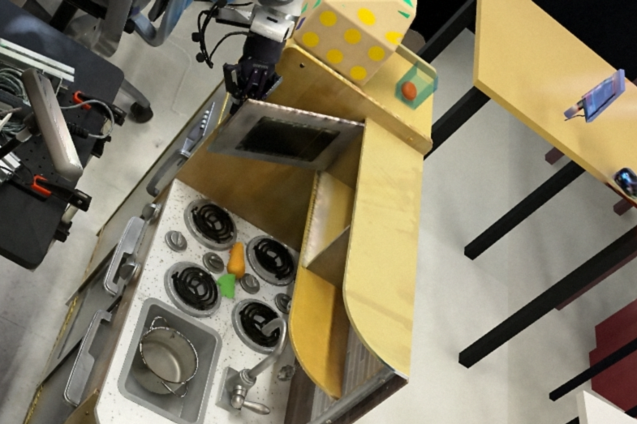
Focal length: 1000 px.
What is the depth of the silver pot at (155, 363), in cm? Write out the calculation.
Real span ~ 13.6 cm
Opposite edges: (152, 391), (179, 331)
Span in pixels = sqrt((179 - 152)**2 + (391 - 331)**2) = 66 px
Distance from the camera = focal length * real span / span in pixels = 1000 * 13.6 / 66 = 206.1 cm
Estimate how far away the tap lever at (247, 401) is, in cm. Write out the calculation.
Real span ~ 7.4 cm
Opposite edges: (232, 397), (267, 407)
Span in pixels = sqrt((267 - 232)**2 + (407 - 397)**2) = 36 px
Distance from the camera = focal length * real span / span in pixels = 1000 * 7.4 / 36 = 205.6 cm
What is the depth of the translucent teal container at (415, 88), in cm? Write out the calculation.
Real span ~ 9.7 cm
Opposite edges: (401, 102), (431, 70)
Span in pixels = sqrt((431 - 401)**2 + (102 - 70)**2) = 44 px
Distance from the camera = focal length * real span / span in pixels = 1000 * 9.7 / 44 = 220.5 cm
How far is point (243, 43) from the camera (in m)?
3.787
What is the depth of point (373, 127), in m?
2.095
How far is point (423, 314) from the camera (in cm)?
354.6
